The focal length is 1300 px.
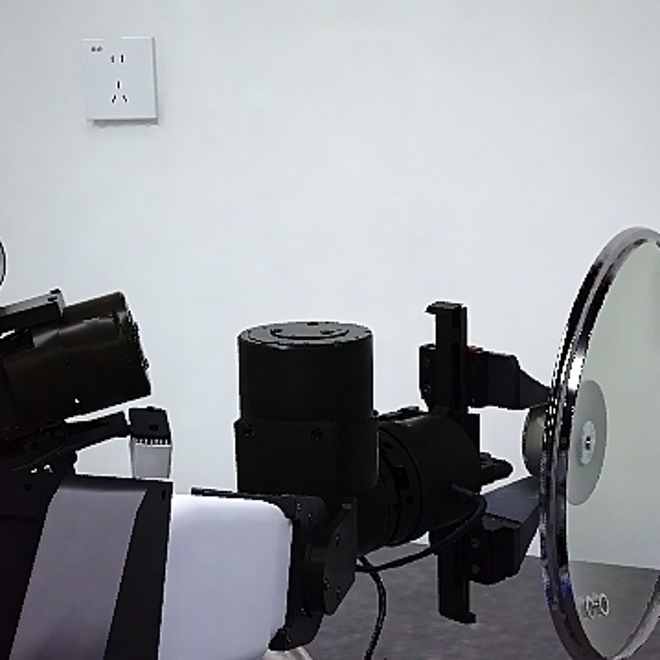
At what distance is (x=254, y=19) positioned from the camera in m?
1.36

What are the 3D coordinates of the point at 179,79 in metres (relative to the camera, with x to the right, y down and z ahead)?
(-0.161, -0.268, 1.401)

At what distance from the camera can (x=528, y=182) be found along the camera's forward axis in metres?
1.28

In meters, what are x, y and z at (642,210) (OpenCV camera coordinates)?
(0.299, -0.114, 1.244)

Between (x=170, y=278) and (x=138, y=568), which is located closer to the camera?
(x=138, y=568)

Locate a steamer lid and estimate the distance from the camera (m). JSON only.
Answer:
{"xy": [616, 438], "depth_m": 0.744}

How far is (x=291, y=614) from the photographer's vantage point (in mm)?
515

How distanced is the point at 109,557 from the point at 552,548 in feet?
1.14

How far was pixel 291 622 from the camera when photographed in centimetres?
51.3

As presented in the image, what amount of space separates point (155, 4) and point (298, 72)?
180mm

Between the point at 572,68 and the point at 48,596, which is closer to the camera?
the point at 48,596

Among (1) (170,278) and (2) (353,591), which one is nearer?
(2) (353,591)

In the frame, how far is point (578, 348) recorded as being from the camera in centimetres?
61.2

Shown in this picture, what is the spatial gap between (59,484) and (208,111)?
43.60 inches

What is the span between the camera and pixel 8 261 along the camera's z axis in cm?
152.6

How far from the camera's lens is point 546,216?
1280 millimetres

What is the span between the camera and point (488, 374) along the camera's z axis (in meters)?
0.67

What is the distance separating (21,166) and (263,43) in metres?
0.33
